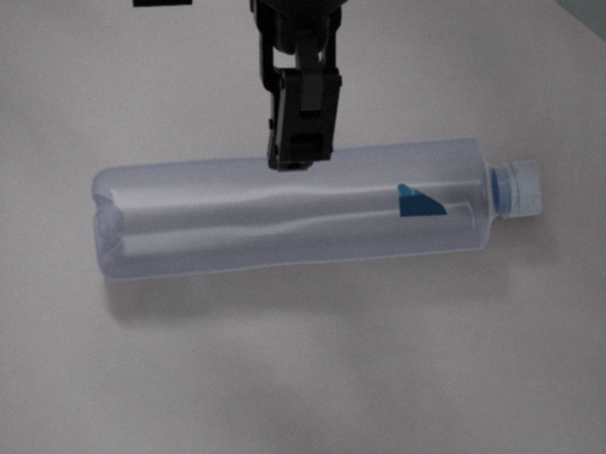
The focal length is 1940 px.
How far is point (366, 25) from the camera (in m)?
1.17
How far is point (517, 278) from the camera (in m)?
1.09
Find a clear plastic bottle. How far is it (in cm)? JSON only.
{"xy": [210, 221], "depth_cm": 103.8}
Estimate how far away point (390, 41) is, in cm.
116.2
